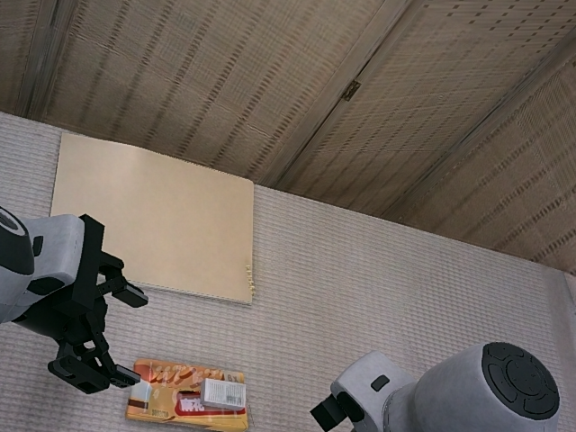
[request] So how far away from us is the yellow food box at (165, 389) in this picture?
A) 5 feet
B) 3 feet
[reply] B
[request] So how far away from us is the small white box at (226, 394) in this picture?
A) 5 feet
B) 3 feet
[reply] B
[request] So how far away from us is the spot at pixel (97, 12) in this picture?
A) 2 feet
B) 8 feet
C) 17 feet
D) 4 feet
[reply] D
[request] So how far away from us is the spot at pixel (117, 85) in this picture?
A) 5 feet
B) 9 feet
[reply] A
